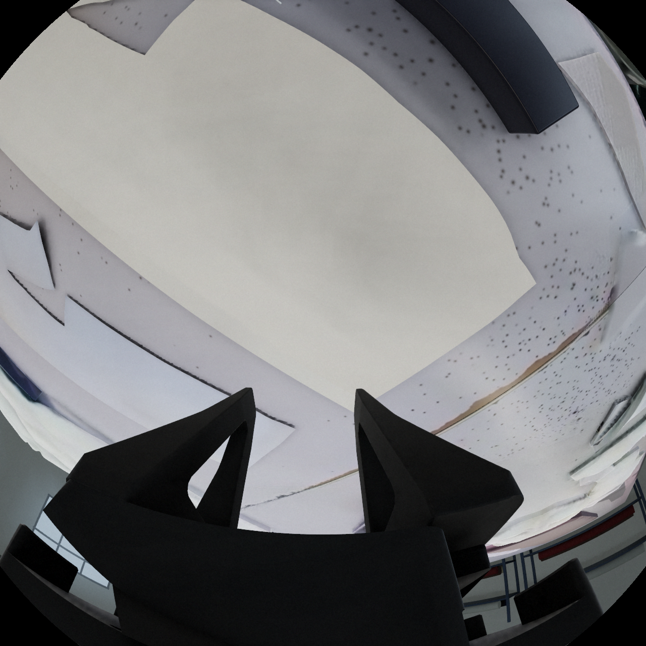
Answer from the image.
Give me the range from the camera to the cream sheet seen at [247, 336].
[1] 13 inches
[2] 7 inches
2
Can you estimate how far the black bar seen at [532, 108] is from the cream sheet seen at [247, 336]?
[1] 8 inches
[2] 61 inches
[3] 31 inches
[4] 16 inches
1
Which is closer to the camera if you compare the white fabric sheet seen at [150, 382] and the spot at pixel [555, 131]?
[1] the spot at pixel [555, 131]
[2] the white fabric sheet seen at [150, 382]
1
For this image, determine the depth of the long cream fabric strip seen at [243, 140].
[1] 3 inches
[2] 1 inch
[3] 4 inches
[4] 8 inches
3
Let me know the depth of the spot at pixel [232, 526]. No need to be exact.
3 inches.
